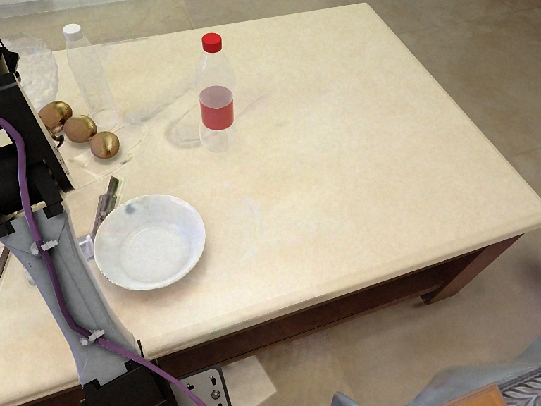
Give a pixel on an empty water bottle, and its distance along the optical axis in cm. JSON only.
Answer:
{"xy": [92, 83], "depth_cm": 74.9}

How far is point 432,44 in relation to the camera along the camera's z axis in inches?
72.92

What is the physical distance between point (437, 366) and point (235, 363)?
523mm

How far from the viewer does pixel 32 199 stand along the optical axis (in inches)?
15.16

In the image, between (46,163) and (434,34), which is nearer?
(46,163)

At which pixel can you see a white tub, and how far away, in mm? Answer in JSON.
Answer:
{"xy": [140, 236], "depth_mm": 696}

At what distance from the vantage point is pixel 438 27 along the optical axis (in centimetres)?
193.8

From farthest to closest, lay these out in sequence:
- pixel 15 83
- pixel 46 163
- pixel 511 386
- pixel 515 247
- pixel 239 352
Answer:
pixel 515 247, pixel 239 352, pixel 511 386, pixel 46 163, pixel 15 83

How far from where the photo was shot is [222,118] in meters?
0.745

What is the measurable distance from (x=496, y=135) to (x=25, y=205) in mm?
1616

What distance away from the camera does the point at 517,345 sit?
1.081m

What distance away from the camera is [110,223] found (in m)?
0.666

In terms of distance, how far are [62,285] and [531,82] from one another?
1976 millimetres

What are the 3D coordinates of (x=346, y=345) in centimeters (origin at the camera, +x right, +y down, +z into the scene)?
(20.2, 37.6, 105.9)

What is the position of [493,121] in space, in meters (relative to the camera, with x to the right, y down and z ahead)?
(0.877, -0.320, 1.578)

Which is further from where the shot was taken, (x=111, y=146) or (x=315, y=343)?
(x=315, y=343)

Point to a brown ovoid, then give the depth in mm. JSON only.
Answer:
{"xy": [101, 141], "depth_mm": 768}

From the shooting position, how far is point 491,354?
106.4cm

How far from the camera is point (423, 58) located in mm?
1791

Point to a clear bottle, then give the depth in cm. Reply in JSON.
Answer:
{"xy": [219, 113], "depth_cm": 73.3}

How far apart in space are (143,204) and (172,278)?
145 millimetres
